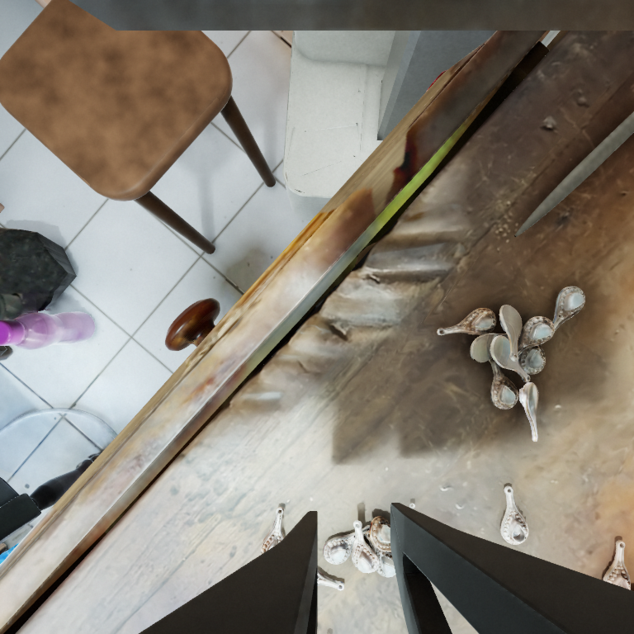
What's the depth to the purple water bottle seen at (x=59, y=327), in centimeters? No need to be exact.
around 81 centimeters
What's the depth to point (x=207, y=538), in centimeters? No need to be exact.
around 13 centimeters
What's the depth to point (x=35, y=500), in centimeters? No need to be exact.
around 70 centimeters
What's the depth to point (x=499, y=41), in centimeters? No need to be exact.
around 17 centimeters
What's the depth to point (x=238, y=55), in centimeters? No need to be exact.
around 92 centimeters
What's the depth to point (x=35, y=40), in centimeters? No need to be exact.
around 50 centimeters
